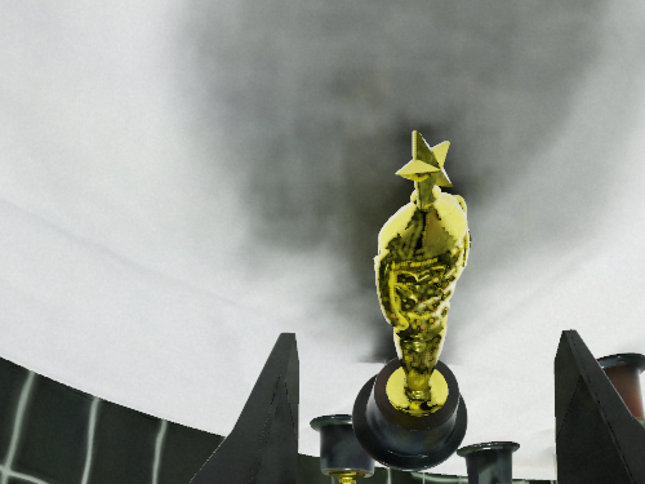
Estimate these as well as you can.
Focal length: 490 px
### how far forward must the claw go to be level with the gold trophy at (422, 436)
Approx. 1.2 inches.

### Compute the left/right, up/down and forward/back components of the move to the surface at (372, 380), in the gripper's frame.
Shift 0.7 inches left, 3.1 inches down and 2.7 inches forward.

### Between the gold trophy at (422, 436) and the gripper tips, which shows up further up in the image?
In the image, the gripper tips appear further up.

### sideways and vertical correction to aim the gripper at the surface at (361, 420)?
About 0.8 inches left and 3.3 inches down.

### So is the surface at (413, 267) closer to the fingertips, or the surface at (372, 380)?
the surface at (413, 267)

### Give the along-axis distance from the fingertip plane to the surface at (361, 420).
Approx. 2.0 inches.

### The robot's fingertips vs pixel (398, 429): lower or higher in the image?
In the image, the robot's fingertips appear higher than pixel (398, 429).

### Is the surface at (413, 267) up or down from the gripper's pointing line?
For pointing at the surface at (413, 267), the required vertical shift in the tool frame is up.

